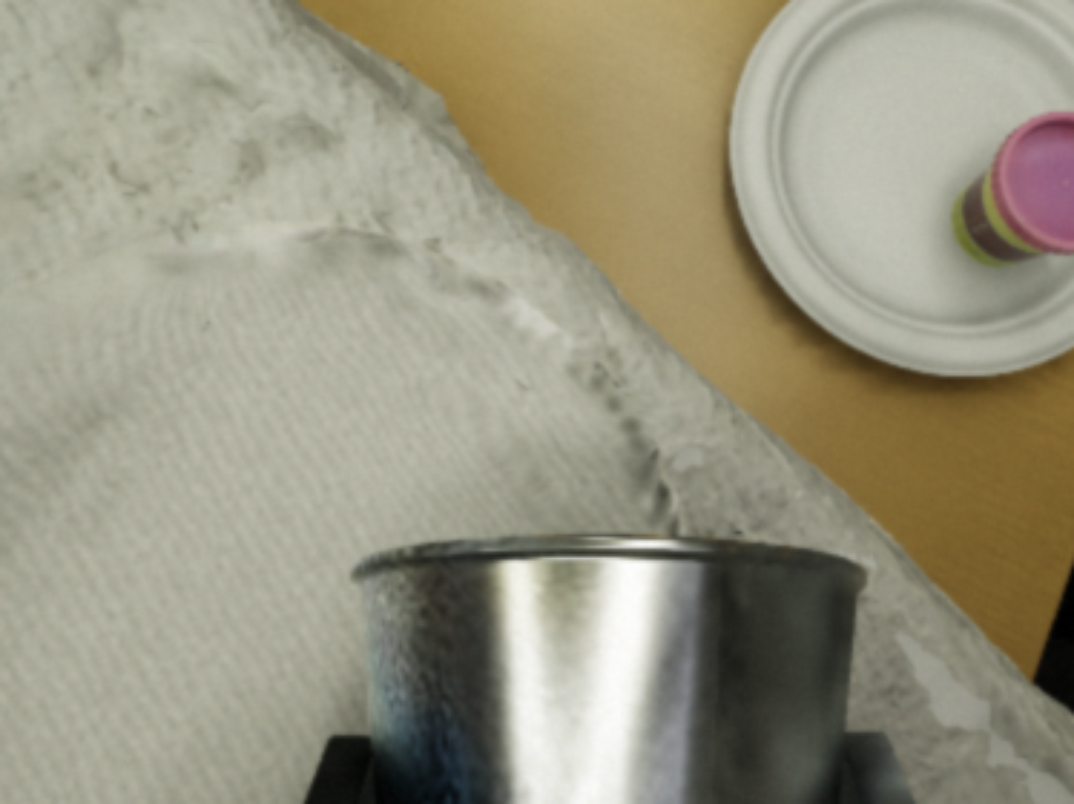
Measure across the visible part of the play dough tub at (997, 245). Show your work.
Physical size ~ 3.4 cm
Edges: (963, 190), (1013, 264)
Apparent size = sqrt((1013 - 963)**2 + (264 - 190)**2) = 89 px
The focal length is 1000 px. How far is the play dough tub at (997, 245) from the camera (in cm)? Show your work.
Distance from the camera = focal length * physical size / apparent size = 1000 * 3.4 / 89 = 38.2 cm
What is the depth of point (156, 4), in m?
0.217
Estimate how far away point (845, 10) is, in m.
0.399
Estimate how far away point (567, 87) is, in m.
0.401
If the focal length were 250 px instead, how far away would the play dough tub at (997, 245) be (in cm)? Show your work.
Distance from the camera = focal length * physical size / apparent size = 250 * 3.4 / 89 = 9.6 cm
